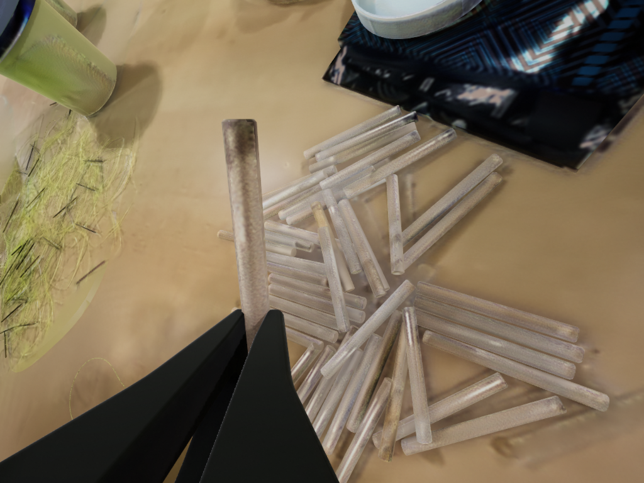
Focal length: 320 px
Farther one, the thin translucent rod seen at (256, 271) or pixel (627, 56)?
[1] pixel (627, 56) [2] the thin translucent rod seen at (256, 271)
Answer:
[1]
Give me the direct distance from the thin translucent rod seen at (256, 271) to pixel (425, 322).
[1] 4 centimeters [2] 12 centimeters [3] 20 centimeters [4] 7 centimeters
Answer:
[2]
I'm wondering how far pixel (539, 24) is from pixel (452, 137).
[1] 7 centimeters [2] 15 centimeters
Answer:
[1]
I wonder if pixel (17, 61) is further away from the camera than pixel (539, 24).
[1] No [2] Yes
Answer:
[2]
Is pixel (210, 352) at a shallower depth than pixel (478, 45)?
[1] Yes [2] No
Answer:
[1]
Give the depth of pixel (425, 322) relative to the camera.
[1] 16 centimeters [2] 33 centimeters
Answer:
[1]
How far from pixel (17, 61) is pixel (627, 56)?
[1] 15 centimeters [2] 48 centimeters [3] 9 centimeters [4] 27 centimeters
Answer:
[2]
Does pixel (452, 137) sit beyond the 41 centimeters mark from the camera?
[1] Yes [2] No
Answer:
[2]
